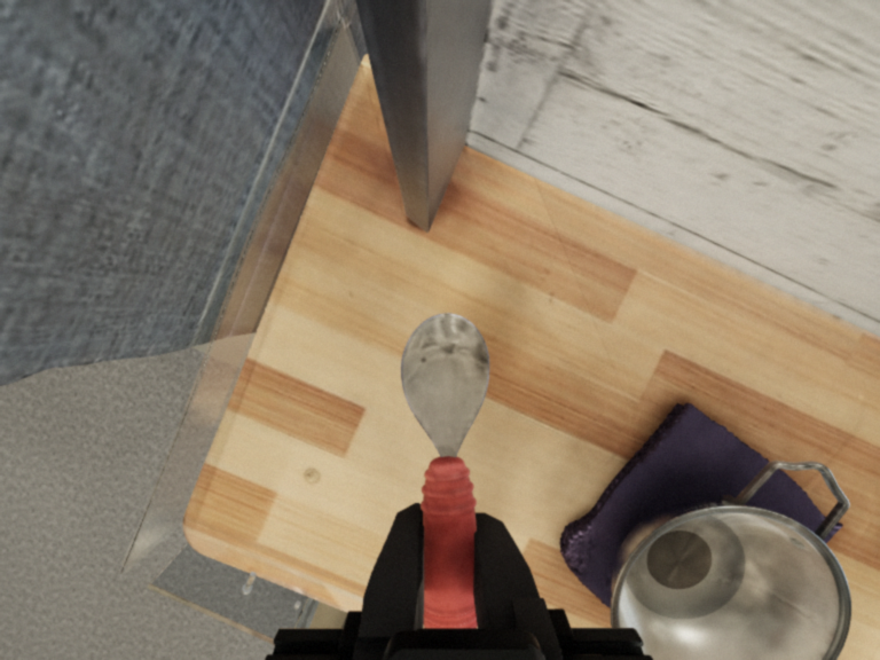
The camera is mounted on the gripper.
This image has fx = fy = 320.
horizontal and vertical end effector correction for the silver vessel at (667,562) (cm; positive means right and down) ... +11.3, +4.3
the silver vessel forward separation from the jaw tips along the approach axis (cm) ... 3.3
